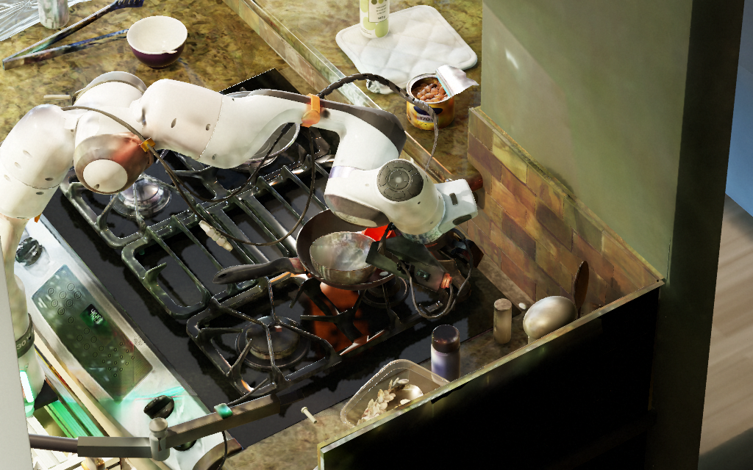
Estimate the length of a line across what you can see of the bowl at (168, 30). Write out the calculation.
Real size ≈ 11.3 cm
Edge pixels: (137, 59), (177, 19)
Apparent size = √((177 - 137)² + (59 - 19)²) = 57 px
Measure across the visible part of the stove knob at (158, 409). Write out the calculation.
Real size ≈ 5.0 cm
Edge pixels: (150, 418), (171, 397)
Apparent size = √((171 - 150)² + (418 - 397)²) = 30 px
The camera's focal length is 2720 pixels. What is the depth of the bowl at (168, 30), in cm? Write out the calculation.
Distance = focal length × real size / apparent size = 2720 × 11.3 / 57 = 539.2 cm
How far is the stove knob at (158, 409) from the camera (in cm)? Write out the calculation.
Distance = focal length × real size / apparent size = 2720 × 5.0 / 30 = 453.3 cm
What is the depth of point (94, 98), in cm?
420.2
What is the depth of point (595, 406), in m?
4.364
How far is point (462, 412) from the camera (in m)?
4.166
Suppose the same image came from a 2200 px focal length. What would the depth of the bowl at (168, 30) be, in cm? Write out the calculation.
Distance = focal length × real size / apparent size = 2200 × 11.3 / 57 = 436.1 cm
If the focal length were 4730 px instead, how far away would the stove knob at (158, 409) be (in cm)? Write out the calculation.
Distance = focal length × real size / apparent size = 4730 × 5.0 / 30 = 788.3 cm
